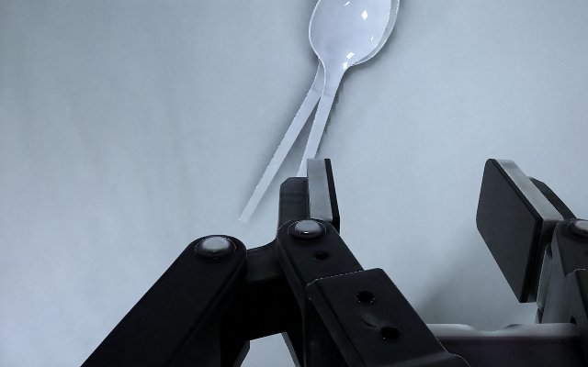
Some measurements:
Verify: TCP axis passes within 1.3 inches of the white plastic spoon near x=320, y=77. -> Yes
does the tool need to go right to center on the point at x=577, y=5 -> Yes
What's the forward offset of the white plastic spoon near x=320, y=77 from the fingertips along the tool axis? -> 5.6 inches
distance gripper fingertips→the point at x=500, y=142? -> 7.2 inches
What's the hand-relative offset to the point at x=412, y=57? -> Right: 1.3 inches; up: 0.0 inches; forward: 5.9 inches
In this picture, how far from the camera is the point at x=577, y=5? -> 11.4 inches
What vertical correction in the tool frame aligns the tool tip with the point at x=577, y=5? -> Up: 1.0 inches
